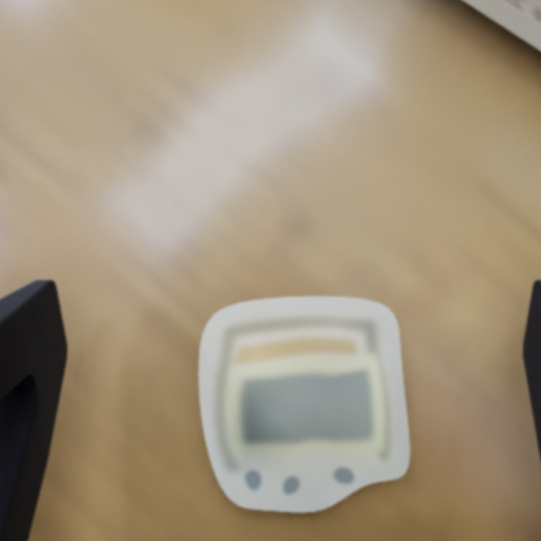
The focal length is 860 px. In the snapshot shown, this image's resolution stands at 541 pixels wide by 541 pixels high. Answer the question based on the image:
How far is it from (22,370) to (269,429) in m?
0.05

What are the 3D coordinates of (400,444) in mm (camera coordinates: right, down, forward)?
(22, 29, 147)

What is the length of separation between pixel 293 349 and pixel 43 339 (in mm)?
45

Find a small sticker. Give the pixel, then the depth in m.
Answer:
(341, 413), 0.147 m

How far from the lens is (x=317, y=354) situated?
14.8 cm

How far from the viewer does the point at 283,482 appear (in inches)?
5.78

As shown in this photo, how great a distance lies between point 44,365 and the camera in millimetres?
123

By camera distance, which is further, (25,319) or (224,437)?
(224,437)

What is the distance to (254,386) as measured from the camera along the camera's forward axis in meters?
0.15

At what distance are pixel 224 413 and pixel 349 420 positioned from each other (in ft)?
0.07

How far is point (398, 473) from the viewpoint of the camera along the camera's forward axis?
146 millimetres

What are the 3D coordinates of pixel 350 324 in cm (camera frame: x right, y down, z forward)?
(1.4, 0.9, 14.9)

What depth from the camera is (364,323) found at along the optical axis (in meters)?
0.15

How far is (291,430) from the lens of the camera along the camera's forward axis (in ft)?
0.48

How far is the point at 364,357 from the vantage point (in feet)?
0.49
